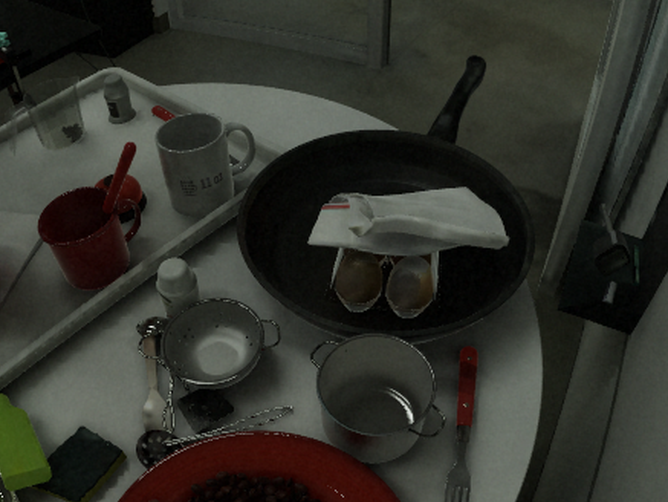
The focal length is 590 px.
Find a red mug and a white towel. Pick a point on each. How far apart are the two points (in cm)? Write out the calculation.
Red mug: pixel (107, 250), depth ≈ 58.6 cm
White towel: pixel (373, 215), depth ≈ 52.1 cm
Difference across the image ≈ 26.8 cm
Depth difference = 58.6 - 52.1 = 6.5 cm
Distance = √(difference across the image² + depth difference²) = √(26.8² + 6.5²) = 27.6 cm
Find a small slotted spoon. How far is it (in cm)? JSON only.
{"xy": [153, 435], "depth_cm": 49.0}
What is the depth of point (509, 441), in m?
0.483
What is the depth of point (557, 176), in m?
1.868
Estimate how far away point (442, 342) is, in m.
0.560
